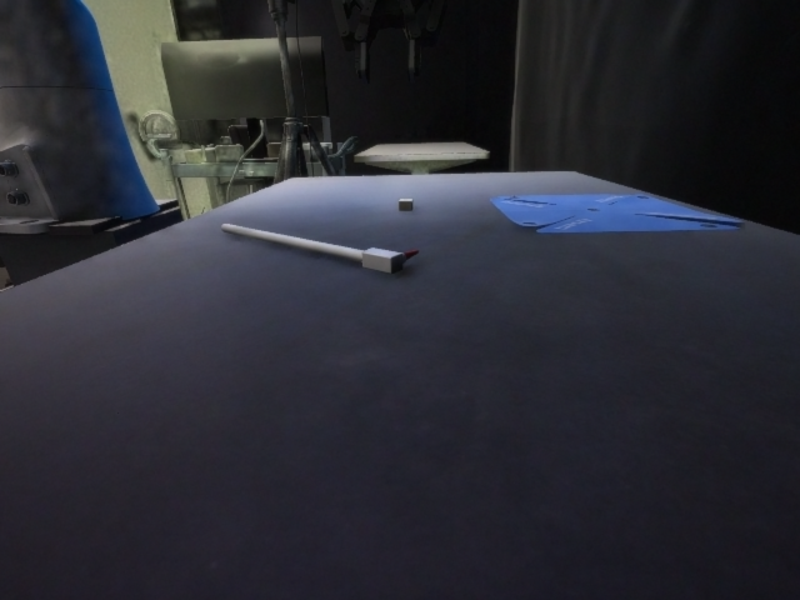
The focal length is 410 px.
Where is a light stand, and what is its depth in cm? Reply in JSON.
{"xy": [293, 166], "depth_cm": 98.6}
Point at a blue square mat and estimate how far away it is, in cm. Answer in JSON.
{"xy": [563, 209], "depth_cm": 47.8}
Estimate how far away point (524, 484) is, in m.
0.116
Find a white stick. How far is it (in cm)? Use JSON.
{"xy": [391, 259], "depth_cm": 27.9}
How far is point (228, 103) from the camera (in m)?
1.555
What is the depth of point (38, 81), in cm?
41.4
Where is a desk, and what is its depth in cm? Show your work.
Position in the image: (394, 155)
Edges: (354, 158), (489, 158)
Span in the image = 489 - 354 = 135 px
True span ≈ 59.2 cm
Distance from the camera = focal length * true span / span in the image = 410 * 59.2 / 135 = 179.8 cm
